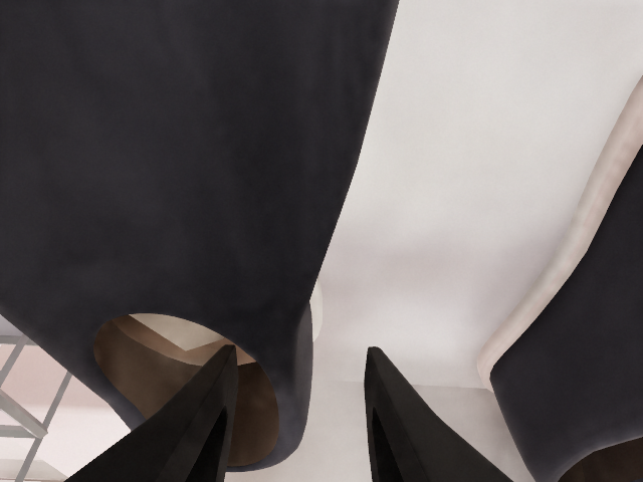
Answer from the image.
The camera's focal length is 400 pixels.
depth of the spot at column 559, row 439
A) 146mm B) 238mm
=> A
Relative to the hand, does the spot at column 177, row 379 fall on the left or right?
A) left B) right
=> A
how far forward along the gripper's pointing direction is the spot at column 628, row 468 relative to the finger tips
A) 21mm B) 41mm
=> A
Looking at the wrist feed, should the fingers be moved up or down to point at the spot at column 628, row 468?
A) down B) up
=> A
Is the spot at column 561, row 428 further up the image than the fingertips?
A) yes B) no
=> B
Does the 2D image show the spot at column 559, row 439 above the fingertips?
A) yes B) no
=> B
